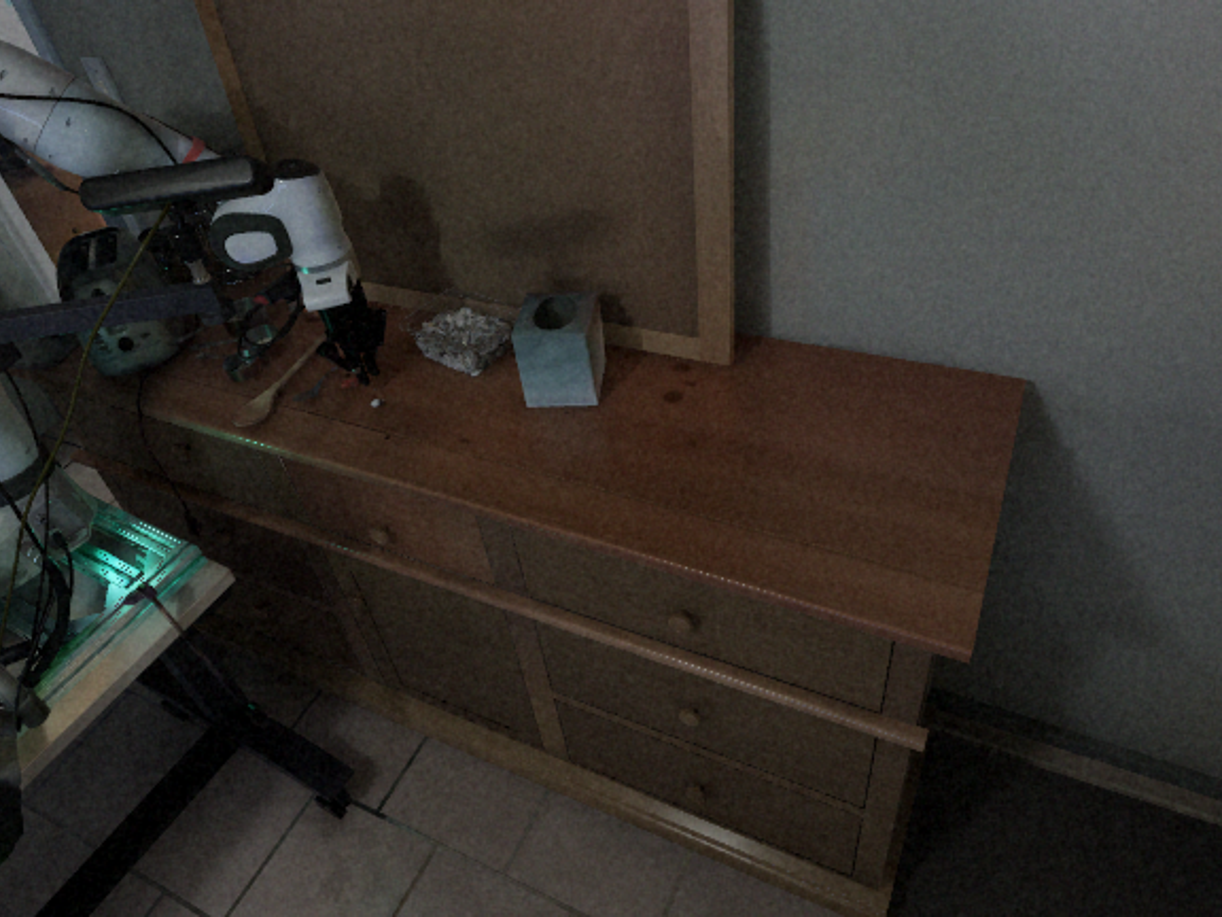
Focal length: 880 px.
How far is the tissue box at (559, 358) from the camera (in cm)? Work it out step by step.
Actual span ~ 17.7 cm
Endpoints: (554, 291), (563, 407)
Span in pixels = sqrt((563 - 554)**2 + (407 - 291)**2) = 116 px
Distance from the camera = focal length * actual span / span in pixels = 880 * 17.7 / 116 = 134.3 cm
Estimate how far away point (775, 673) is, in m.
1.234
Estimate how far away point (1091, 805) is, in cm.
161.9
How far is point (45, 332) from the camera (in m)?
0.841
